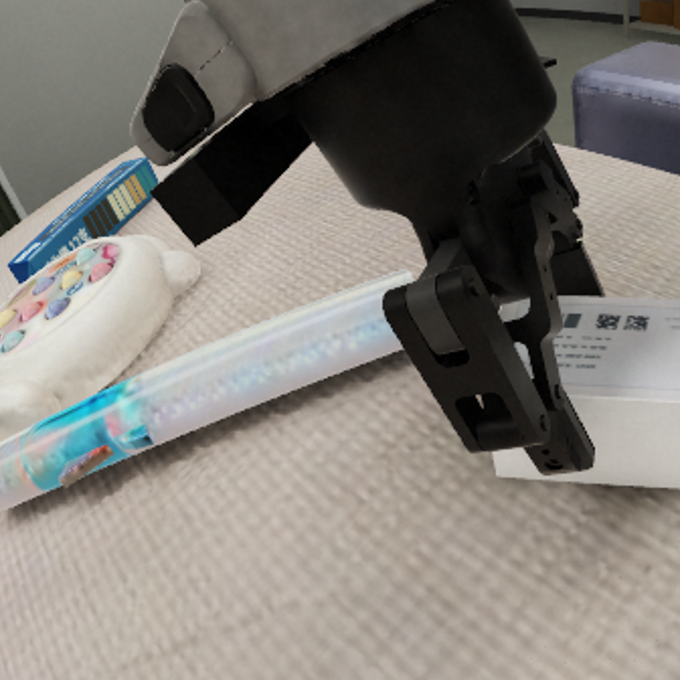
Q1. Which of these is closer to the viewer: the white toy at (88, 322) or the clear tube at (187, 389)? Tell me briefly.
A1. The clear tube.

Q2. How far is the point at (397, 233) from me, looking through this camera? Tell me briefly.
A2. Close to 435 millimeters.

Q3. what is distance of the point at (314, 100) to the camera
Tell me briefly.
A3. Somewhere near 150 millimeters.

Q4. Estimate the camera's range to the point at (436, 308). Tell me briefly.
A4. Close to 142 millimeters.

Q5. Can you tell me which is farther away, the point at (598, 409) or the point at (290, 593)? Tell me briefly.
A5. The point at (290, 593) is the farther one.

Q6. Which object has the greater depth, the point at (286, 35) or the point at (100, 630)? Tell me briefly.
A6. The more distant is the point at (100, 630).

